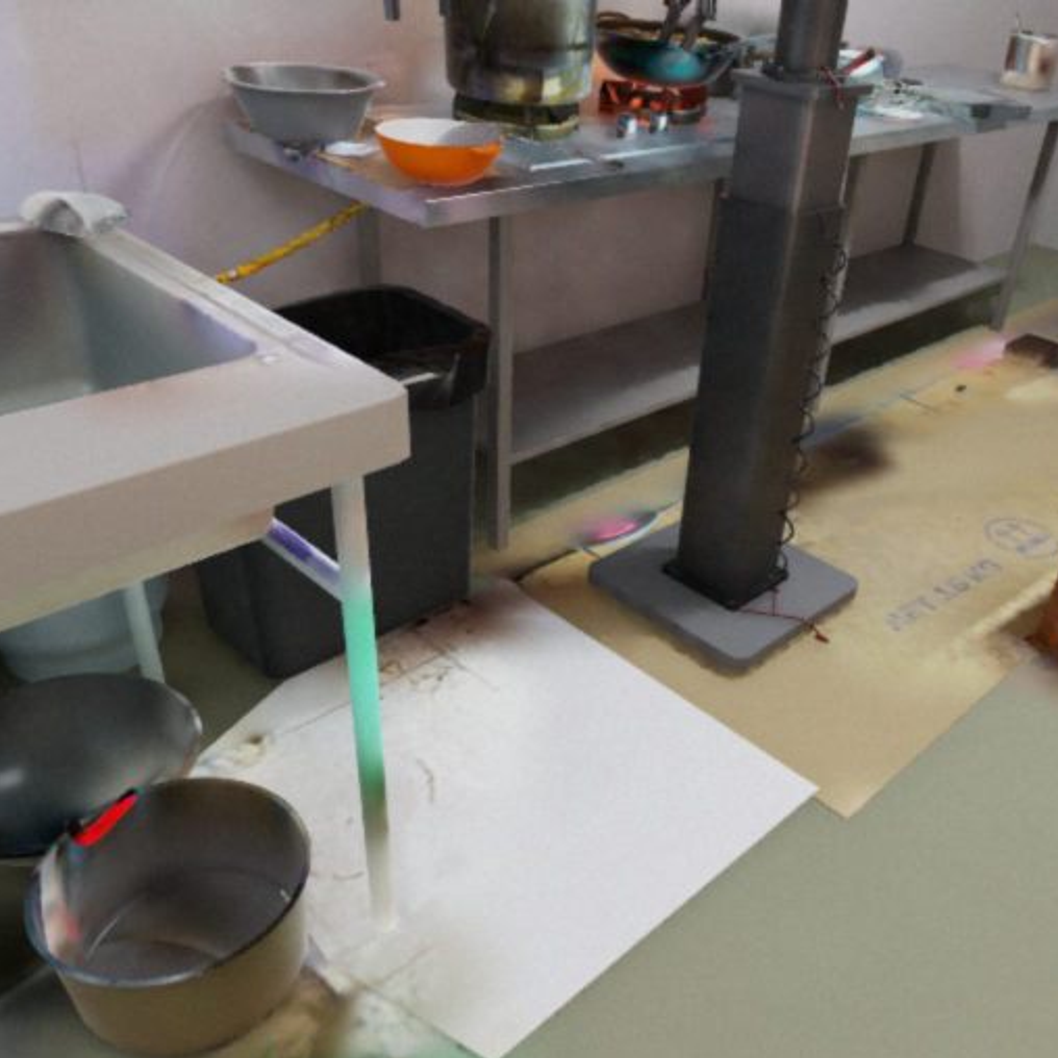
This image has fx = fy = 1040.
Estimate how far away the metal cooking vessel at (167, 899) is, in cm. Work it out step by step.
Physical size ≈ 34.0 cm
Endpoints: (167, 781), (167, 1053)
Size in pixels = 1053 - 781 = 272 px
Distance = focal length · physical size / size in pixels = 1040 · 34.0 / 272 = 130.0 cm
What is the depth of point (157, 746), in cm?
161.5
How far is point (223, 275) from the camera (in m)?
1.784
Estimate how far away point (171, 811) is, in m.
1.401
